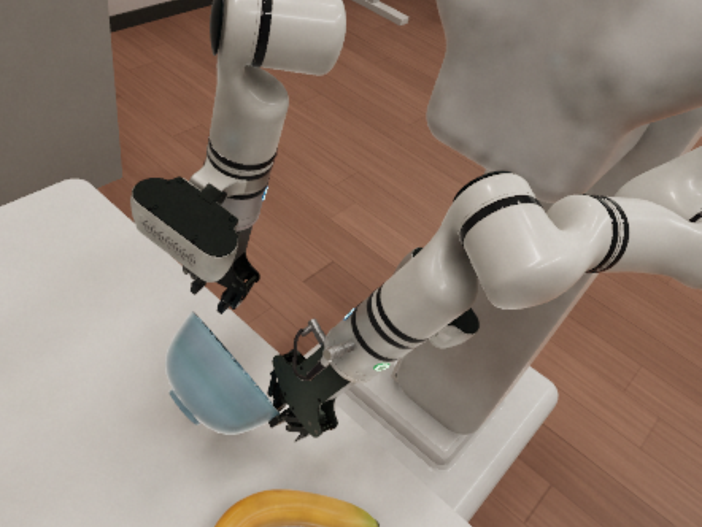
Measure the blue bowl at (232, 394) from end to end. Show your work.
Actual size ~ 12.1 cm
Edges: (171, 341), (247, 431)
Size in the image = sqrt((247 - 171)**2 + (431 - 341)**2) = 118 px
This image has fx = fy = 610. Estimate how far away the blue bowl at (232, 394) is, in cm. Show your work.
Distance = focal length * actual size / size in the image = 610 * 12.1 / 118 = 62.6 cm
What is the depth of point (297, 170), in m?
2.354
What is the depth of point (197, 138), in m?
2.400
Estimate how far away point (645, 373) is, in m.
1.909
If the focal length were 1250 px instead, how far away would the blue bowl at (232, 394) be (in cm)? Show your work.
Distance = focal length * actual size / size in the image = 1250 * 12.1 / 118 = 128.2 cm
